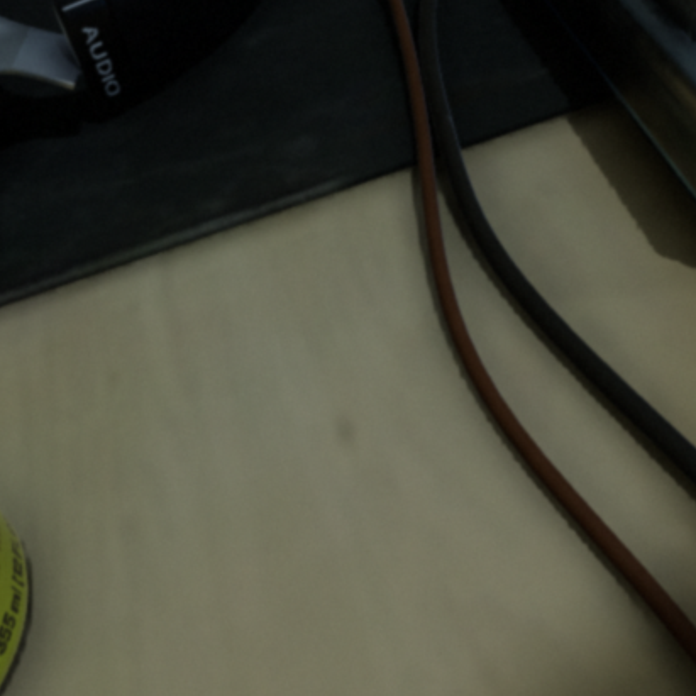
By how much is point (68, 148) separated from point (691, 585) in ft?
0.710

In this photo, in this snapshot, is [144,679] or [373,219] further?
[373,219]

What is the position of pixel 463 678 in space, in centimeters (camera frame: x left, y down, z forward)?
(-1.9, 5.5, 13.8)

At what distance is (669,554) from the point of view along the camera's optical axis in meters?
0.145

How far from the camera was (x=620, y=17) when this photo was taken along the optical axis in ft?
0.652

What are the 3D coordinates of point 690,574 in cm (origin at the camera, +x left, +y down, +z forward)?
(-5.6, 3.8, 14.2)

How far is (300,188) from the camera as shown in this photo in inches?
8.77

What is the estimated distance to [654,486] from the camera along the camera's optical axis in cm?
15.3

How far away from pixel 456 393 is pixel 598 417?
0.091 ft

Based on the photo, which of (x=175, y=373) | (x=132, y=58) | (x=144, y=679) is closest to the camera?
(x=144, y=679)

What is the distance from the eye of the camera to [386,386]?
0.179 metres

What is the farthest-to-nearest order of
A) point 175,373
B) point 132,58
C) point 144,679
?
point 132,58 → point 175,373 → point 144,679

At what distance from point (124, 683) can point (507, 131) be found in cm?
16.0

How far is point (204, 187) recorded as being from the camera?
0.233 m

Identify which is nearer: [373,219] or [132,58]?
[373,219]

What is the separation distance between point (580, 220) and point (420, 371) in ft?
0.175

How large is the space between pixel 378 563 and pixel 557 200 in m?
0.099

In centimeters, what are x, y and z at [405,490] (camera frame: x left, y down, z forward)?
(-1.1, 2.8, 16.3)

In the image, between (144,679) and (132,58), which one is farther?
(132,58)

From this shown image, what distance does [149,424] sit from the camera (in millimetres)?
187

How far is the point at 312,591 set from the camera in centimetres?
15.3

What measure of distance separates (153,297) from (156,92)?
0.092 m

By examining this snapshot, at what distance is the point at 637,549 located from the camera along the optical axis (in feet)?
0.480
